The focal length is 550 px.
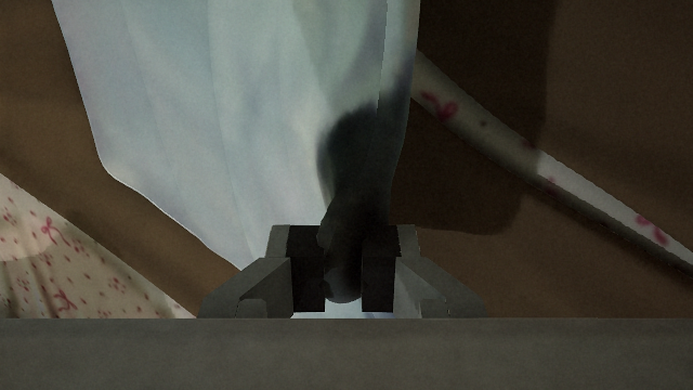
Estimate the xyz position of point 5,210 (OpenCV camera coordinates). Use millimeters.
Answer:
(-283, 13, 460)

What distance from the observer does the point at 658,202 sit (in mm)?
219

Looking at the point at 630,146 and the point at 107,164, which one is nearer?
the point at 630,146

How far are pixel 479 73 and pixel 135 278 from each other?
0.312m

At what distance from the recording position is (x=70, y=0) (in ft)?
0.962

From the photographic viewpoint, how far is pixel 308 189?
7.44 inches

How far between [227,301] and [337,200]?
4.0 cm

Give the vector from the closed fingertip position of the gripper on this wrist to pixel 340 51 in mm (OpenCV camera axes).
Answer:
(-1, -52, -8)

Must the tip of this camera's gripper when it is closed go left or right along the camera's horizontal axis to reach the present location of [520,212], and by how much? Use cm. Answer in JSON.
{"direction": "right", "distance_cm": 7.9}

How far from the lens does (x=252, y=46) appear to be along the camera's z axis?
7.86 inches

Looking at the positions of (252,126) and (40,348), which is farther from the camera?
(252,126)

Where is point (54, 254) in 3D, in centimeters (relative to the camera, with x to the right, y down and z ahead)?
(-24.2, 4.9, 45.8)

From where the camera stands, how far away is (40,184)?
1.338 ft

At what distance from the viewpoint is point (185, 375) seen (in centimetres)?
9.0

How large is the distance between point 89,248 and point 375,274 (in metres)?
0.361

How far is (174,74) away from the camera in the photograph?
0.866 ft

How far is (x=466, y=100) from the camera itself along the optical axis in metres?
0.248

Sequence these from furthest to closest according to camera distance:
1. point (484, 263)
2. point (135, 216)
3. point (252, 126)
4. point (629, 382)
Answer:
point (135, 216)
point (484, 263)
point (252, 126)
point (629, 382)

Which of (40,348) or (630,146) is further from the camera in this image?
(630,146)

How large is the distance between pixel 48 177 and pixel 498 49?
0.333m

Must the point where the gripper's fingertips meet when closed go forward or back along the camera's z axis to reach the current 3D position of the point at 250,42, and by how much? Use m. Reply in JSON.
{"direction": "forward", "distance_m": 0.045}

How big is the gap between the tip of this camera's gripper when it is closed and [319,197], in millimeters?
27

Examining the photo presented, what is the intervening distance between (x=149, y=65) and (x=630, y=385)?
0.844 ft

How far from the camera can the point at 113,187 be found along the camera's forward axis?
0.373 metres

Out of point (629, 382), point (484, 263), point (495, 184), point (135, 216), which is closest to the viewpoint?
point (629, 382)

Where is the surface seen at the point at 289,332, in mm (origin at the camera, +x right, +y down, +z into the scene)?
(-10, 25, 99)
